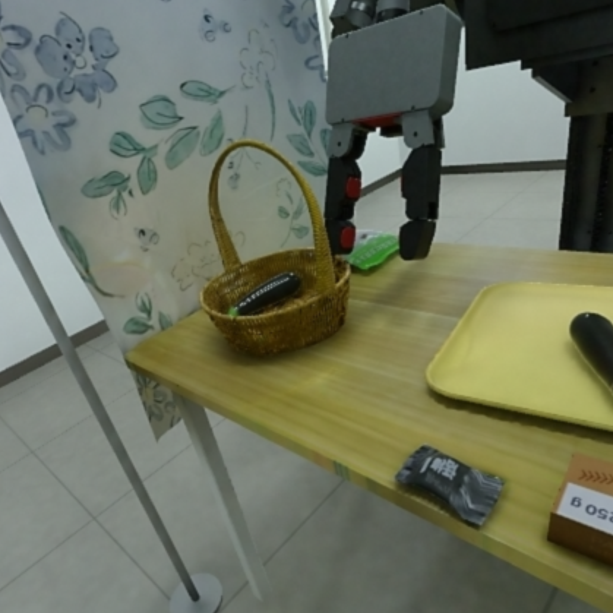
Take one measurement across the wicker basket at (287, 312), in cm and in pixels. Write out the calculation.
Real size ≈ 28.1 cm
Edges: (269, 355), (285, 159)
Size in pixels = √((285 − 269)² + (355 − 159)²) = 197 px
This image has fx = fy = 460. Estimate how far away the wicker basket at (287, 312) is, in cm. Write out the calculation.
Depth = focal length × real size / size in pixels = 460 × 28.1 / 197 = 65.6 cm
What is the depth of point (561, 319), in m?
0.628
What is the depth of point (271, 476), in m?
1.531
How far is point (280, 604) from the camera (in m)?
1.148
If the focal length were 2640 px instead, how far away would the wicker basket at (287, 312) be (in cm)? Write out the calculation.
Depth = focal length × real size / size in pixels = 2640 × 28.1 / 197 = 376.6 cm
